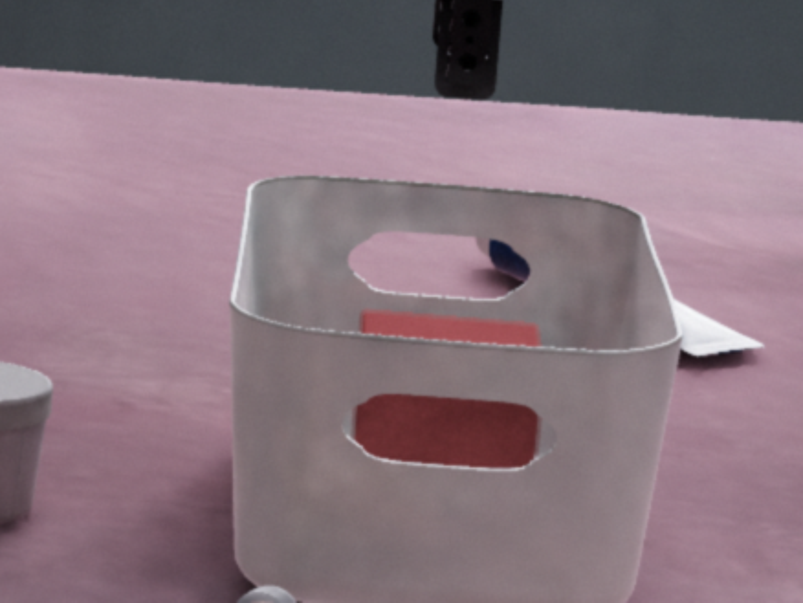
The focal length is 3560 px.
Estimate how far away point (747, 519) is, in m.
1.415
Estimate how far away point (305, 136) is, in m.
2.043
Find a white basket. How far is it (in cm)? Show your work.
Location: (484, 526)
Edges: (231, 389), (672, 389)
Span in the image = 672 - 231 = 441 px
Physical span ≈ 15.6 cm
Depth = focal length * physical span / span in the image = 3560 * 15.6 / 441 = 125.9 cm
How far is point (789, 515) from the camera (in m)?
1.423
